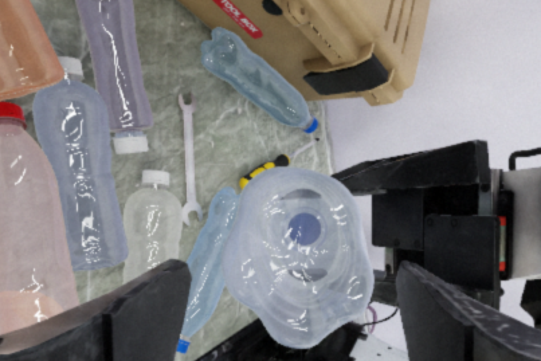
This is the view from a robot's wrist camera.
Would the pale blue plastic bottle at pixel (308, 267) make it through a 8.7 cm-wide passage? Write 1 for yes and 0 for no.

1

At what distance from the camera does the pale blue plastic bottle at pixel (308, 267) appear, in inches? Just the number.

5.2

